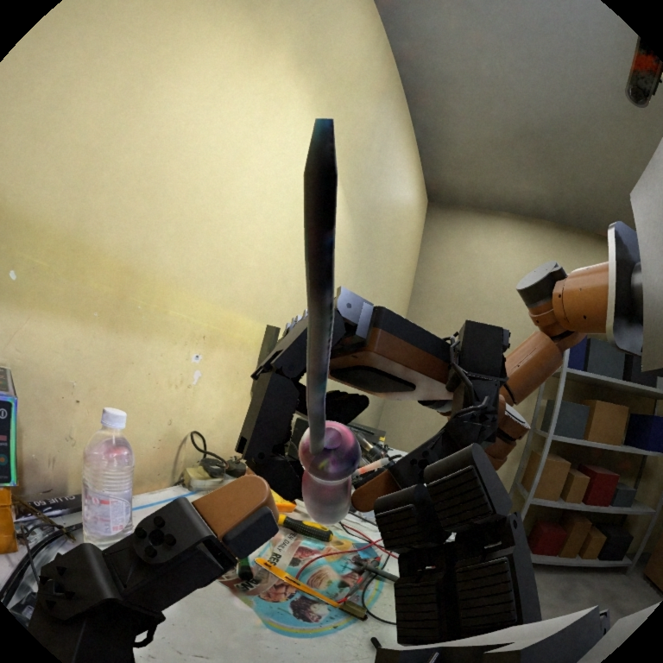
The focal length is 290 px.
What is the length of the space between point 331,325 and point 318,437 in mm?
48

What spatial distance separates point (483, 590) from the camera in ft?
0.205

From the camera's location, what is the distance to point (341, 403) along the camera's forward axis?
9.49 inches

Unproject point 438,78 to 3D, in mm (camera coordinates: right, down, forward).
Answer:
(586, -1377, 1109)

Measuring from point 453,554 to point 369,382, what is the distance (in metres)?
0.168

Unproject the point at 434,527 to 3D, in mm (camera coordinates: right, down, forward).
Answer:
(42, 79, 96)

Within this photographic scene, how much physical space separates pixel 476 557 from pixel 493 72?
182.2cm

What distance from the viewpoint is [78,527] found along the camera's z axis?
0.699 feet

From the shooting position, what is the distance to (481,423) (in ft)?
0.509

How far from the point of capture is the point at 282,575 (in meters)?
0.304

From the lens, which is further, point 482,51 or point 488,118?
point 488,118

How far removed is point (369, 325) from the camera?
19.4 cm

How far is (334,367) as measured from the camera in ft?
0.821

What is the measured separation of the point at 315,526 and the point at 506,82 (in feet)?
6.439

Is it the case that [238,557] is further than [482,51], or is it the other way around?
[482,51]

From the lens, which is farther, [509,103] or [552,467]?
[552,467]

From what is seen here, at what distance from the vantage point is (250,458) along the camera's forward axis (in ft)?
0.465

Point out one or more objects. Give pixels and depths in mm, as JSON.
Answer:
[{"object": "yellow black screwdriver", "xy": [318, 531], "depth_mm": 420}, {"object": "clear plastic water bottle", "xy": [98, 490], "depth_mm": 208}]
